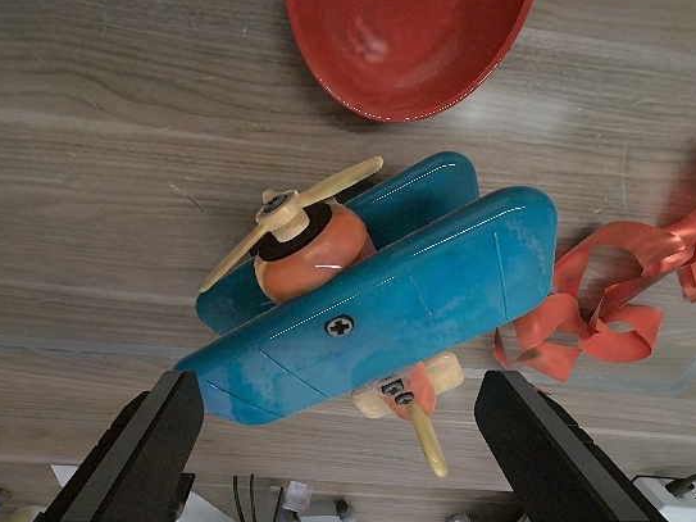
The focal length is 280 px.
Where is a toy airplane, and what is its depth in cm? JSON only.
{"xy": [339, 277], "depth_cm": 14.9}
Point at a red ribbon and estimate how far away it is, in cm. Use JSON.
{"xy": [549, 314], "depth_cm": 31.8}
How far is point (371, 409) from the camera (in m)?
0.300
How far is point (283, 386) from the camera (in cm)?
19.1
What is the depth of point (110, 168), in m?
0.265
